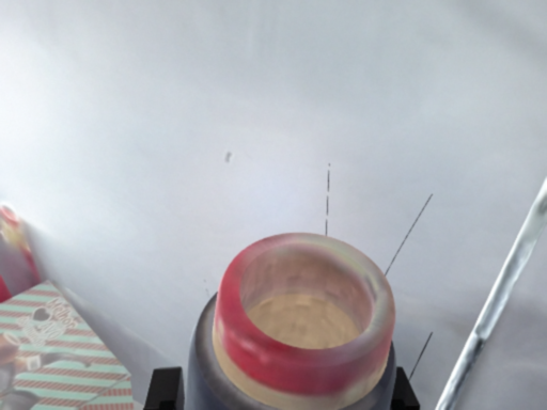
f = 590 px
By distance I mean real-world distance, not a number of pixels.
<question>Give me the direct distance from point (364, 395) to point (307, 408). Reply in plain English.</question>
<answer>Between point (364, 395) and point (307, 408), the distance is 0.014m.</answer>
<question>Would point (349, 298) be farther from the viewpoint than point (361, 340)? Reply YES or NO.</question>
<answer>YES</answer>
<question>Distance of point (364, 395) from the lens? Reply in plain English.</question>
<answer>Seen from the camera, point (364, 395) lies at a depth of 0.130m.</answer>
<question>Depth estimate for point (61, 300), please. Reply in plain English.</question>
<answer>The camera sees point (61, 300) at a depth of 0.511m.</answer>
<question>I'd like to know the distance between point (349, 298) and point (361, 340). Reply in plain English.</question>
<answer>A straight line from point (349, 298) to point (361, 340) would be 0.025m long.</answer>
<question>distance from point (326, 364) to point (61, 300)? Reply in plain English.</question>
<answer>In the real scene, point (326, 364) and point (61, 300) are separated by 0.441m, point to point.</answer>
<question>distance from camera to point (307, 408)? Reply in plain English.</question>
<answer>Looking through the camera, point (307, 408) is about 0.124m away.</answer>
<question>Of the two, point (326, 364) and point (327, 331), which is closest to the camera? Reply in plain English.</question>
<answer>Checking point (326, 364) against point (327, 331), the one with less depth is point (326, 364).</answer>
